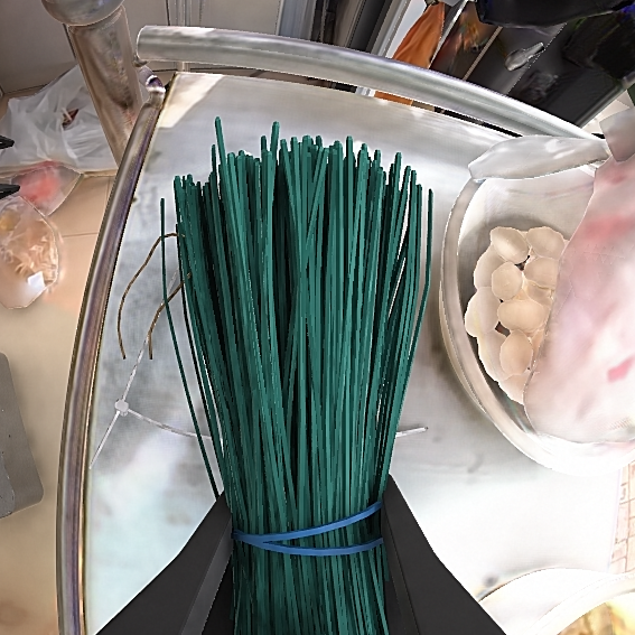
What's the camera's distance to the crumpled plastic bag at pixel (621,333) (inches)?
Around 4.1in
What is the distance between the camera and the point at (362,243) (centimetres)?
Around 9.1cm
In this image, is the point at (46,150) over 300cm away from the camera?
Nope
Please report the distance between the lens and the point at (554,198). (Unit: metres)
Around 0.184m
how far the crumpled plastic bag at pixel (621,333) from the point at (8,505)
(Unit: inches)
Around 50.9in
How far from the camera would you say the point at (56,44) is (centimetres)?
Around 123.4cm
